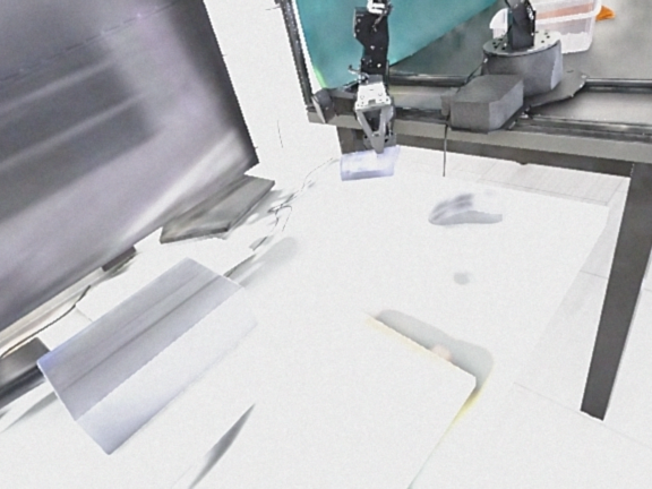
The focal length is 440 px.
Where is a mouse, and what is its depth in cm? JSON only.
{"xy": [456, 213], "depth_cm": 56.4}
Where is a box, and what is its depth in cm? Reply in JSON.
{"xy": [163, 360], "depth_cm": 43.3}
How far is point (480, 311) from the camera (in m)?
0.456
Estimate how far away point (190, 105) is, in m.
0.697
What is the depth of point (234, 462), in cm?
37.0
